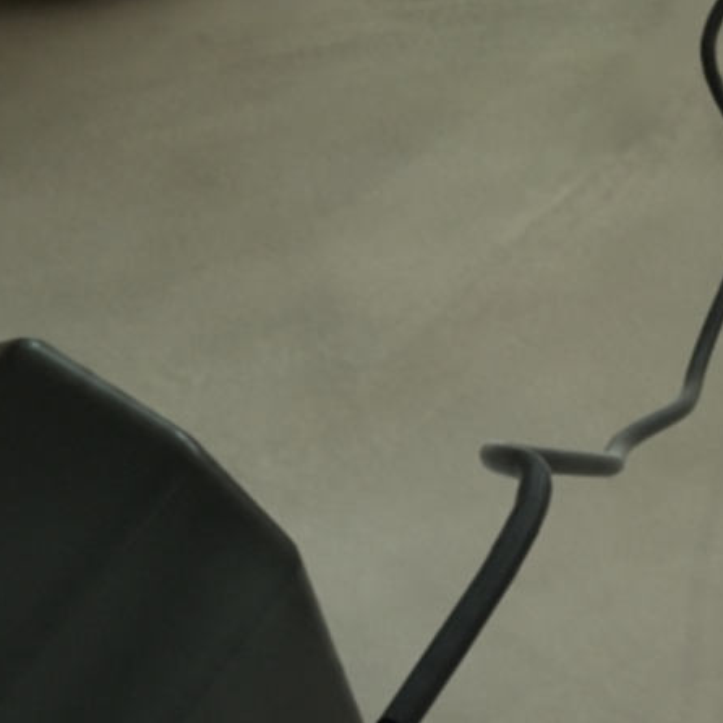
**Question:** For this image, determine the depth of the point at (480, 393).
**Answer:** 21.7 in

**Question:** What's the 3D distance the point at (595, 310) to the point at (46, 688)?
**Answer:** 14.9 in

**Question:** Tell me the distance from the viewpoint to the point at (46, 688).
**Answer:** 7.4 in

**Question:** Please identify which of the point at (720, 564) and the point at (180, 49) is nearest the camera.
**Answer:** the point at (720, 564)

